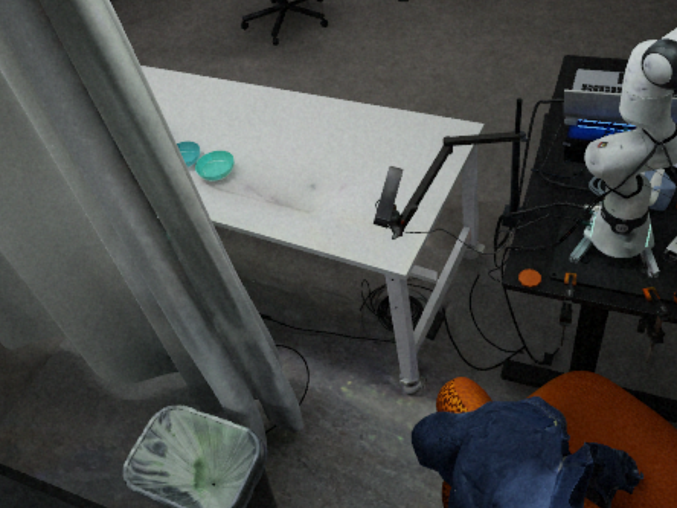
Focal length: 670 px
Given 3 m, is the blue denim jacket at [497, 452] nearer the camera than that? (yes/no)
yes
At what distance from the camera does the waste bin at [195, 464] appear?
2.2 m
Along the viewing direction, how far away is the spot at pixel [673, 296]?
1.9 m
